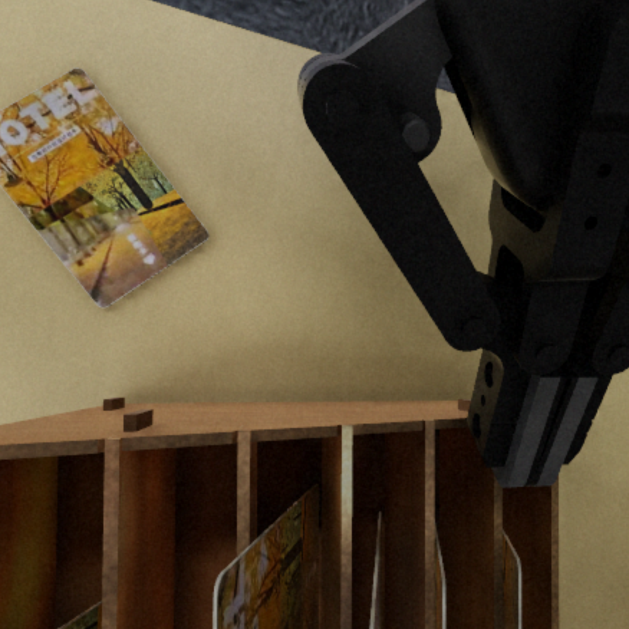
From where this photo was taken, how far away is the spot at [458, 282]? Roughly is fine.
0.10 metres
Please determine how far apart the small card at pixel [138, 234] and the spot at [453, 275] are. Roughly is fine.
0.17 metres
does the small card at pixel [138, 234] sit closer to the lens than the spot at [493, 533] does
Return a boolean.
False
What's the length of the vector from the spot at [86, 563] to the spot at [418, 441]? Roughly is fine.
0.10 metres
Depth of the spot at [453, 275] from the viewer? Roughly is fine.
0.10 metres
